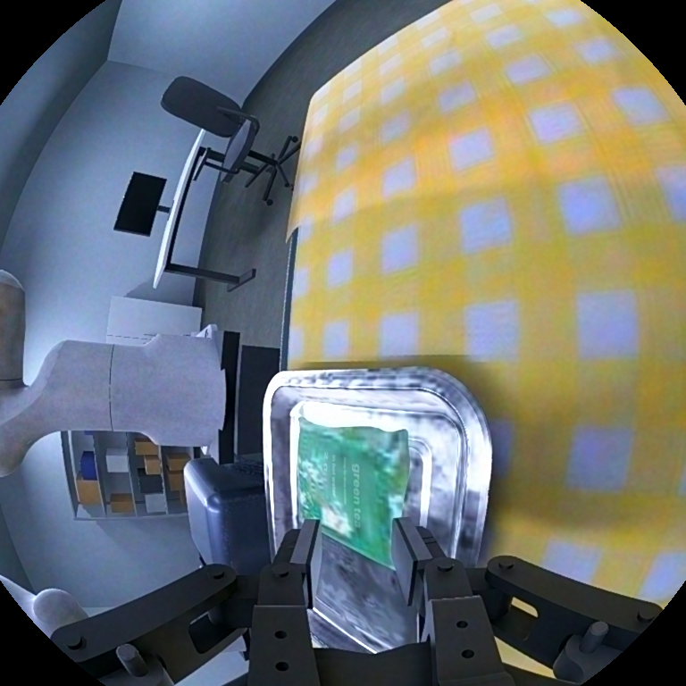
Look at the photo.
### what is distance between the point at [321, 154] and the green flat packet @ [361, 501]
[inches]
Around 11.7 in.

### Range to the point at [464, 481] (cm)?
Approximately 10.0 cm.

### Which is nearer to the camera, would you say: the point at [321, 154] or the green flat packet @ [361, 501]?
The green flat packet @ [361, 501], I think.

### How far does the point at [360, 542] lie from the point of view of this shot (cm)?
The camera is 15.4 cm from the point at [360, 542].

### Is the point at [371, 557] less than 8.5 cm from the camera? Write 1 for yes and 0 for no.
0

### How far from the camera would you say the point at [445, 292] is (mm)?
It's roughly 139 mm from the lens.

